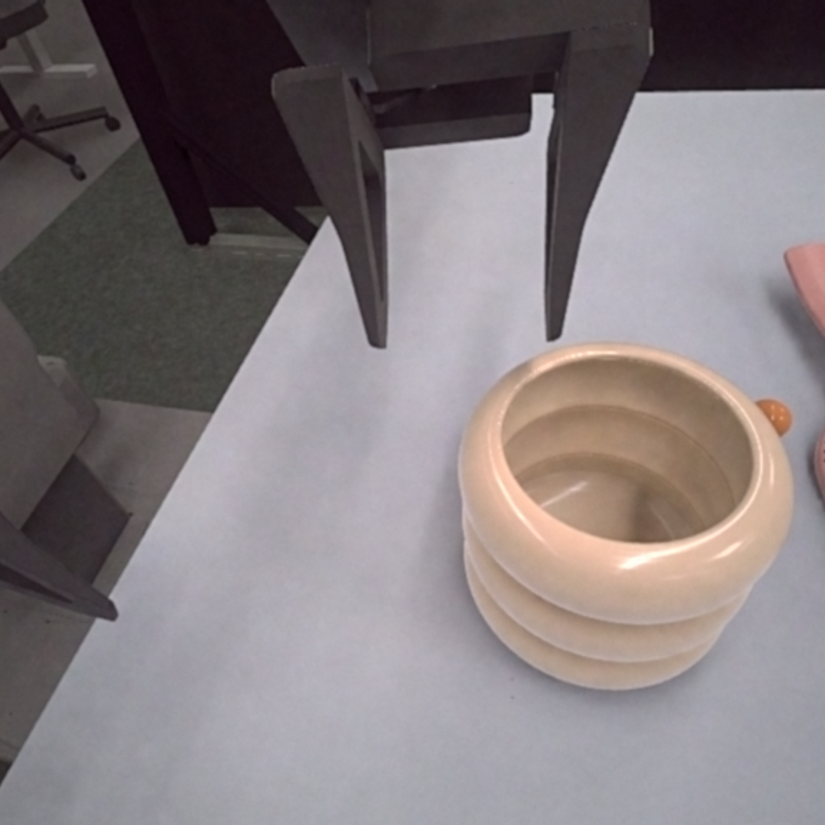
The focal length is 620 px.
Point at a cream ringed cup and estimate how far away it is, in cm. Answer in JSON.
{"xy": [576, 464], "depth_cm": 28.9}
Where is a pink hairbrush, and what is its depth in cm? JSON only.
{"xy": [814, 267], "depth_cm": 33.5}
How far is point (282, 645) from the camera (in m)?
0.268
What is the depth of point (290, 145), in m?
1.563
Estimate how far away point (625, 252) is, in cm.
40.6
